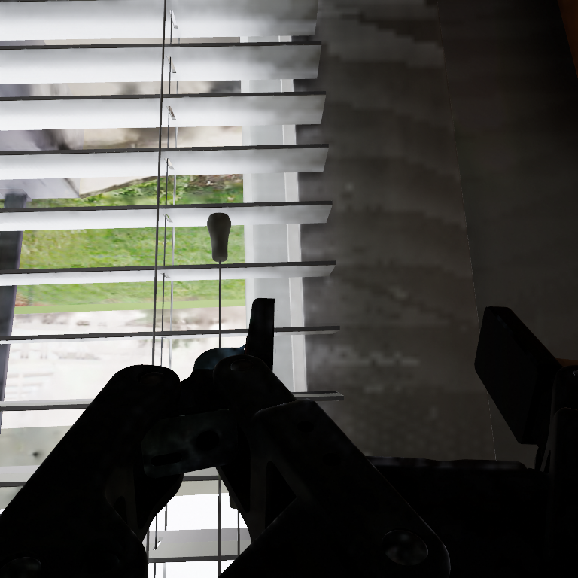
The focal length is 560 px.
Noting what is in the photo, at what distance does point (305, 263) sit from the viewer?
372 mm

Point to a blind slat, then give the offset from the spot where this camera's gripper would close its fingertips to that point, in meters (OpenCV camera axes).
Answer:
(93, 68), offset (-0.182, -0.186, 0.275)

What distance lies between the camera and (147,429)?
0.346 ft

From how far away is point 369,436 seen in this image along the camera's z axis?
408 millimetres

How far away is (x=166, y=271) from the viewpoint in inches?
14.78

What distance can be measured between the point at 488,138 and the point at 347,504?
1.714ft

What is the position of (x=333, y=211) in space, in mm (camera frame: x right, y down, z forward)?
(35, -62, 453)

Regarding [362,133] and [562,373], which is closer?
[562,373]

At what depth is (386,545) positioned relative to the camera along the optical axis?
7.2 cm

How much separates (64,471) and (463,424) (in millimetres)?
371

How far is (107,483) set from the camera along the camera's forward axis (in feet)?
0.292

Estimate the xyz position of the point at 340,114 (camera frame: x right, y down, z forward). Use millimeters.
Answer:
(44, -147, 476)

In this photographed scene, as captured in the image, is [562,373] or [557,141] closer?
[562,373]

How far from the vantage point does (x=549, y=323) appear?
1.588 ft

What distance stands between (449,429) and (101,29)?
0.425 m

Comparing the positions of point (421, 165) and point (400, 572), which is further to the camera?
point (421, 165)

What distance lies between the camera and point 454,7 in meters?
0.581

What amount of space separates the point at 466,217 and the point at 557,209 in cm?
8.7
